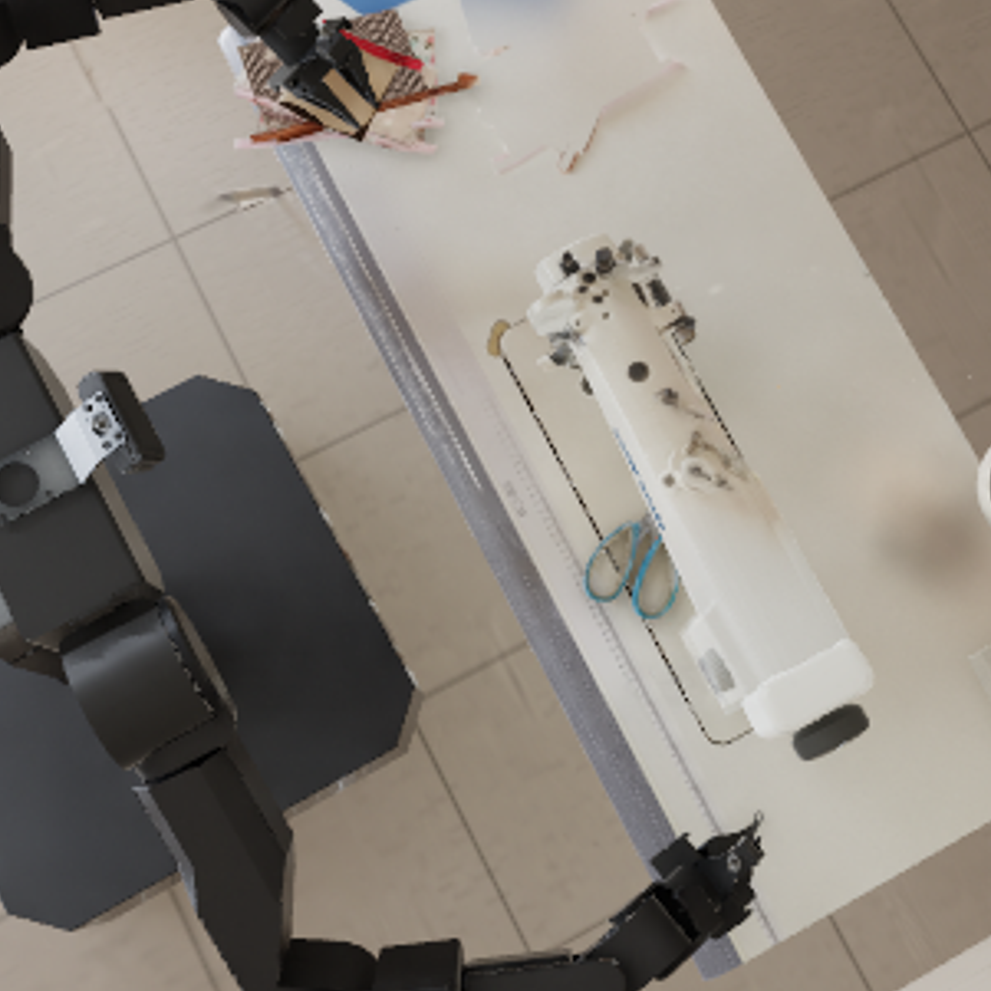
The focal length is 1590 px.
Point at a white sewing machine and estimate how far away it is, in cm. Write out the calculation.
Location: (623, 363)
Edge pixels: (554, 253), (804, 723)
Apparent span = sqrt((804 - 554)^2 + (723 - 253)^2) = 532 px
Actual span ≈ 52.0 cm
Depth = focal length * actual span / apparent span = 1590 * 52.0 / 532 = 155.4 cm
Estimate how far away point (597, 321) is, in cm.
157.5
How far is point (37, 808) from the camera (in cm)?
213.6
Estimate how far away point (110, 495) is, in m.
1.452
